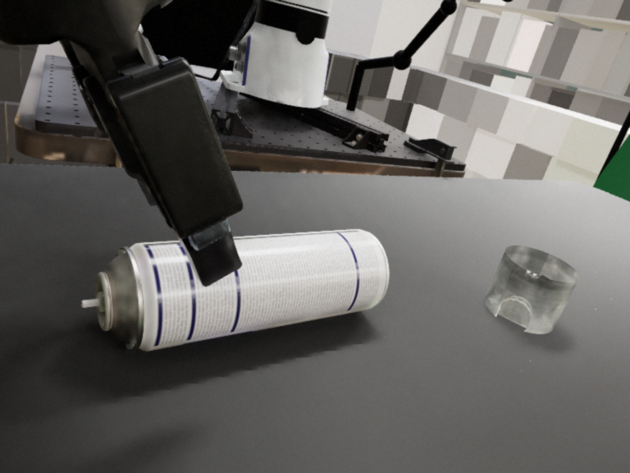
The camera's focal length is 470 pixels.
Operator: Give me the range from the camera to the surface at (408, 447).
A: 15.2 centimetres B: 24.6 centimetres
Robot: B
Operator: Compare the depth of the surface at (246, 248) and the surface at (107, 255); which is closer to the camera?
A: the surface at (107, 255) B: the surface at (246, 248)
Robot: B
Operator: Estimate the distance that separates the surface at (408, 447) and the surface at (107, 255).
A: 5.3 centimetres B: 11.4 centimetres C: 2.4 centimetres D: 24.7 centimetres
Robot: D
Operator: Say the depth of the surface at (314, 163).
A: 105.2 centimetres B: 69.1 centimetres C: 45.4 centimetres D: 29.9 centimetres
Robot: B
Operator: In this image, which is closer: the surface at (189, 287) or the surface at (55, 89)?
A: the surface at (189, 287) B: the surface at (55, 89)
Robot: A
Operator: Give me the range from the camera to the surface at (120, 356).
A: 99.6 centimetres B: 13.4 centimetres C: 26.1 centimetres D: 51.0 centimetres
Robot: C
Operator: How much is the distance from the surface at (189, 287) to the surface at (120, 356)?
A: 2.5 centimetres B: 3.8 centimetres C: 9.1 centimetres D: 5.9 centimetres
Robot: D
